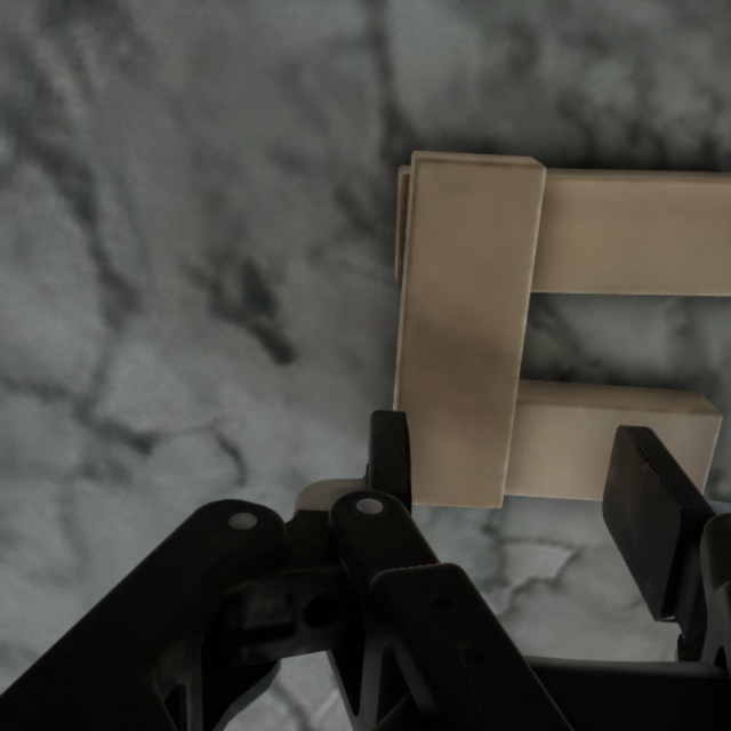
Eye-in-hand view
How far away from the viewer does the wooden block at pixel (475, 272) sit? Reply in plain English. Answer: About 16.2 cm.
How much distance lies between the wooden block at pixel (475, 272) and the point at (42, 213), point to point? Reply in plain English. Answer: Close to 10.1 cm.
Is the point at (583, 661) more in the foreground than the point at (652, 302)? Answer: Yes
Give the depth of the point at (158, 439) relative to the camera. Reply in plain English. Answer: Somewhere near 20.9 cm.
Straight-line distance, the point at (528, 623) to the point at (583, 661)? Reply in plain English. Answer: Somewhere around 13.9 cm.
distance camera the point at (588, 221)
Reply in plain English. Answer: I'd say 17.4 cm.
